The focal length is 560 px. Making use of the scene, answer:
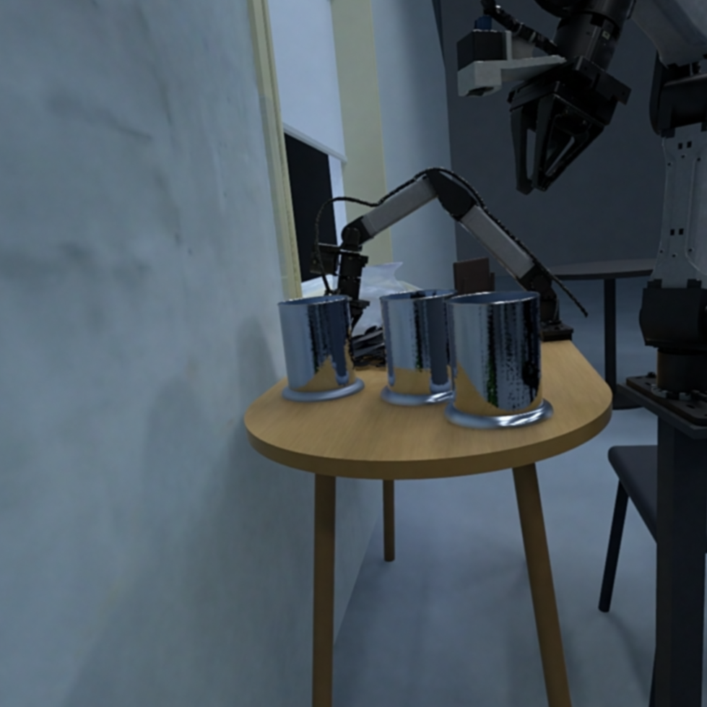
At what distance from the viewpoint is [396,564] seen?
5.790 ft

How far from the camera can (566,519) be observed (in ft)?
6.308

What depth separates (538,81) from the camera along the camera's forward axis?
1.676ft

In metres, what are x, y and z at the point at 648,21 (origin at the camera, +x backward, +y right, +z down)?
(-0.601, 0.317, -0.357)

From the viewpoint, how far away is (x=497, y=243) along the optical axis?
1.295 metres

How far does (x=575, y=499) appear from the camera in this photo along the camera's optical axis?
2055 mm

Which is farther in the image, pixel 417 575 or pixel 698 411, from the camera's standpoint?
pixel 417 575

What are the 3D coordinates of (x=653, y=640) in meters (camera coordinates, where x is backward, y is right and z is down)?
(-1.340, 0.721, 0.688)

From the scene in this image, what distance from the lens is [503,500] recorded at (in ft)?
6.911

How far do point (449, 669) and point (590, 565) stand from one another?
0.594 m

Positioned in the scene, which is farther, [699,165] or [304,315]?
[304,315]

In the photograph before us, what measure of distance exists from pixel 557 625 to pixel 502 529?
1070mm

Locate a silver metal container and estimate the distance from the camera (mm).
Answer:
(478, 355), 746 mm

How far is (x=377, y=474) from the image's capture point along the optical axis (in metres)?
0.689

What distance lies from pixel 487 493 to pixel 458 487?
126mm

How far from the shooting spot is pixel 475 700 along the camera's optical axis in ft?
4.013

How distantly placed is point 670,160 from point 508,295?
0.861 feet

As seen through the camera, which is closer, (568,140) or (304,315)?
(568,140)
